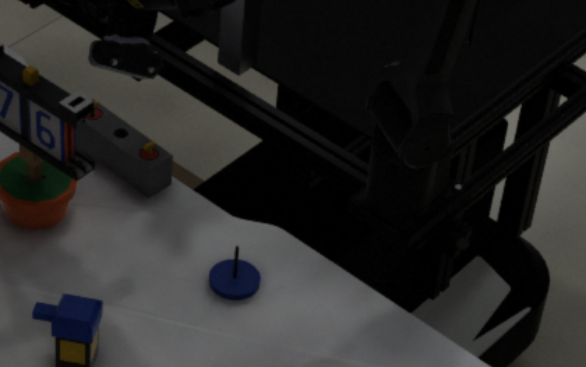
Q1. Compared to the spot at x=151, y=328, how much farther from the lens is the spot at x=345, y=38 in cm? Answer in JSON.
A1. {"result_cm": 40}

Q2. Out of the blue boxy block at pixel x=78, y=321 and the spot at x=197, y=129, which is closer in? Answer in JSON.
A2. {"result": "blue boxy block at pixel x=78, y=321"}

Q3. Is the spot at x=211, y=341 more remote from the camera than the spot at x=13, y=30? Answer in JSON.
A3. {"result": false}

